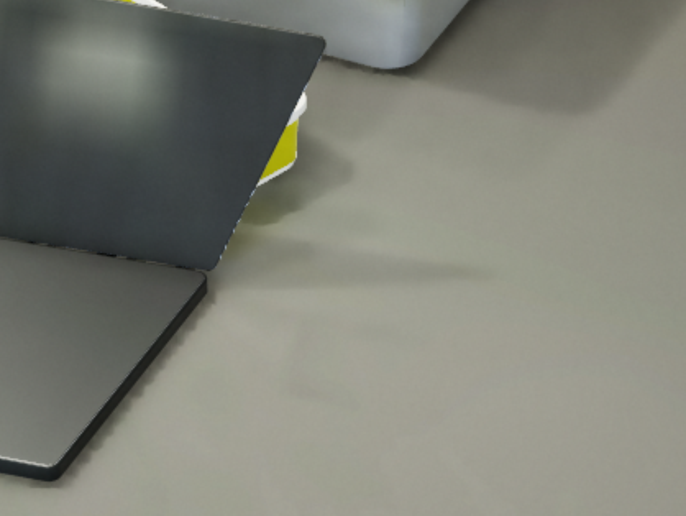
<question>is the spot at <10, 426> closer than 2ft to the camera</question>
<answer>No</answer>
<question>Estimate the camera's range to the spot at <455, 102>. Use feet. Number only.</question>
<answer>5.6</answer>
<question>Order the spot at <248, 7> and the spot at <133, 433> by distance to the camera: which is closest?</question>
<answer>spot at <133, 433></answer>
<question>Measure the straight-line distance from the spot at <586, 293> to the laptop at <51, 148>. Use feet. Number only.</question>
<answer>1.2</answer>
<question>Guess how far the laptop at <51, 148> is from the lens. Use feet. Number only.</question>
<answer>5.1</answer>
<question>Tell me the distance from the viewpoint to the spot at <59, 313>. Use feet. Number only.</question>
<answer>4.9</answer>
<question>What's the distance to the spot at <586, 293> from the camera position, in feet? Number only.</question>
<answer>5.0</answer>
